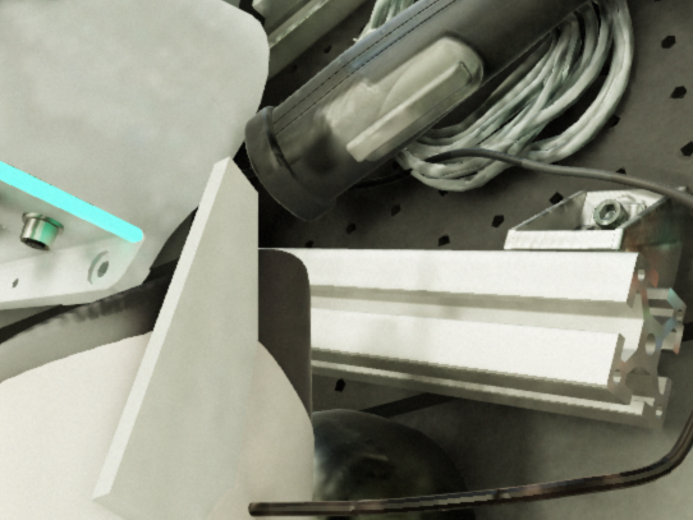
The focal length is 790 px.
Which is at less depth: the grey cable located at (552, 72) or the surface at (96, 355)?
=> The surface at (96, 355).
What is the true 3D distance from the black cylinder located at (363, 87) to the grey cable located at (552, 72) (centimetres)?
=> 7.2 centimetres.
How far away from the viewer does the black cylinder located at (363, 87) sit (centimetres)?
=> 30.8 centimetres.
How far is the surface at (373, 317) from me, looking through this camera (centimetres)?
=> 26.8 centimetres.
How far away does the surface at (532, 132) sit from the point where this was shot (centimetres)?
=> 29.5 centimetres.
Estimate the distance from the camera to the surface at (418, 311). Report lengths in centimetres.
=> 27.3 centimetres.
Estimate how far from the lens the surface at (365, 239) is. Report lengths in centimetres.
=> 35.0 centimetres.
